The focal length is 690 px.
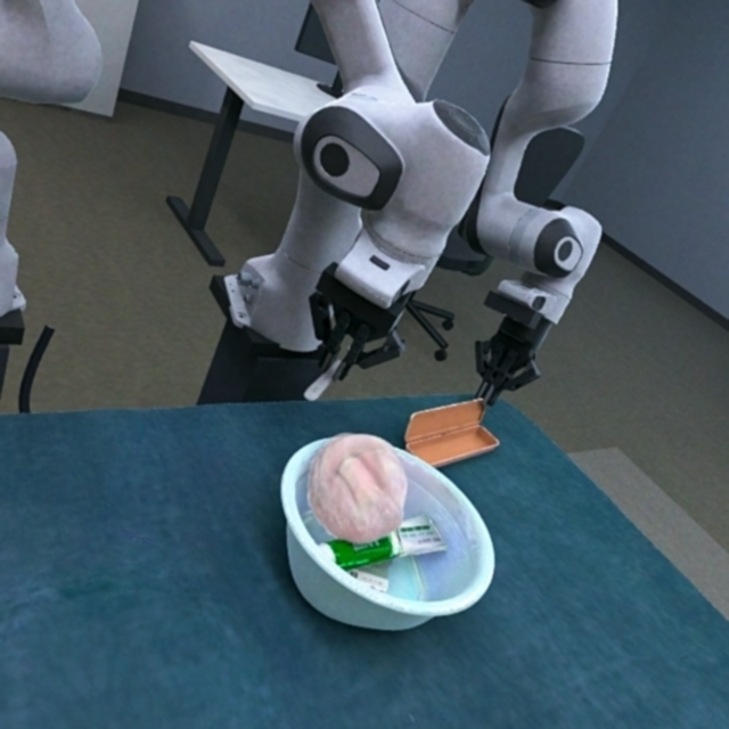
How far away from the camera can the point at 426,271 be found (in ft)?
2.385

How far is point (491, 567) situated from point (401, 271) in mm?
346

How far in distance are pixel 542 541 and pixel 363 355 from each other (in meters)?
0.421

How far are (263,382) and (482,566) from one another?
518 mm

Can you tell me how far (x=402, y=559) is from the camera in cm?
85.8

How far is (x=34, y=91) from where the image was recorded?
75.0 cm

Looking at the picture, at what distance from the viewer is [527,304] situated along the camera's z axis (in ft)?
3.486

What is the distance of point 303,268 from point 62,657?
64.5cm

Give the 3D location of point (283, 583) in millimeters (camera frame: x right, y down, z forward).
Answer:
(-90, 241, 757)

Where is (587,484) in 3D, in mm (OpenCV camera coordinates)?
(389, 210, 1203)

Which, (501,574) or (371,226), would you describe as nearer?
(371,226)

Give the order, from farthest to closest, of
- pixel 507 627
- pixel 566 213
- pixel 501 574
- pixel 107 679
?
pixel 566 213 → pixel 501 574 → pixel 507 627 → pixel 107 679

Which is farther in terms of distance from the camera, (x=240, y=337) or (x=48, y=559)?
(x=240, y=337)

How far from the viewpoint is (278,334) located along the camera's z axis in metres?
1.116

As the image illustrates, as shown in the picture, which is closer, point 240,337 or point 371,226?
point 371,226

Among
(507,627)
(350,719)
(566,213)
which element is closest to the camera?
(350,719)

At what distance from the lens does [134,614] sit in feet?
2.151

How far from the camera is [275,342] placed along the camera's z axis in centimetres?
111.8

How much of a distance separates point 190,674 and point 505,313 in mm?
698

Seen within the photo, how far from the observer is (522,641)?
0.832 m

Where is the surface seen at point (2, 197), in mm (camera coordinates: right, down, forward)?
(-422, -195, 803)

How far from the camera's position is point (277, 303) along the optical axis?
1100 millimetres

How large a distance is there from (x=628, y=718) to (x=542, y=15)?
2.849 feet
